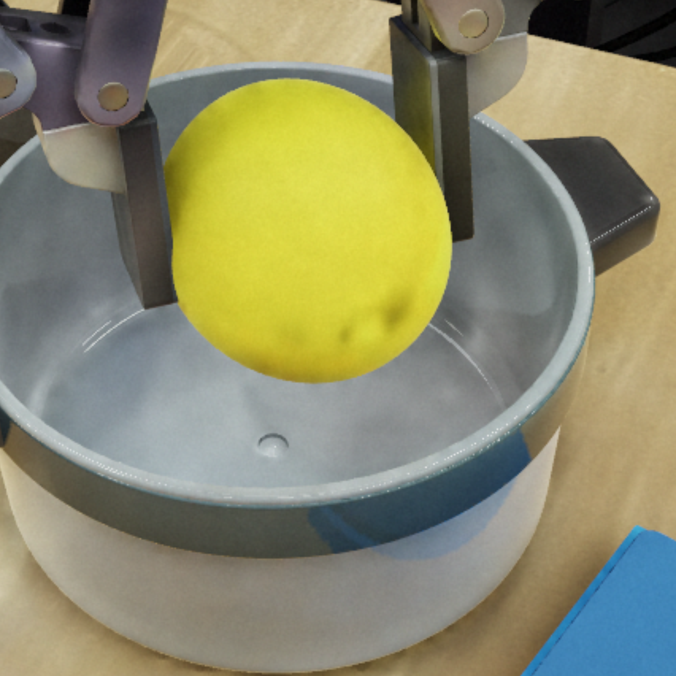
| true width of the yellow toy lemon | 1.9 inches. |
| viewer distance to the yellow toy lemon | 11.7 inches. |
